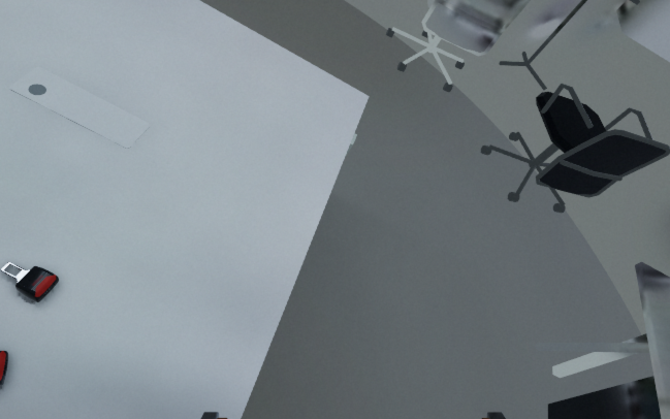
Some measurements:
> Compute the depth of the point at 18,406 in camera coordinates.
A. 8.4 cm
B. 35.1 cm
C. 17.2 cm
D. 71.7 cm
D.
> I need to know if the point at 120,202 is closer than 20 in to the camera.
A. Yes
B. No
B.
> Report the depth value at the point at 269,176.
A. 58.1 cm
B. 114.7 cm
B.
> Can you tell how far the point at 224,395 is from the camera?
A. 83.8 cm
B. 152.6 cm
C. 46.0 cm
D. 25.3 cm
A.
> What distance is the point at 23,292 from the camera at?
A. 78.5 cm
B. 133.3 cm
A.
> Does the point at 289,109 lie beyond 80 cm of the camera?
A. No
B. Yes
B.
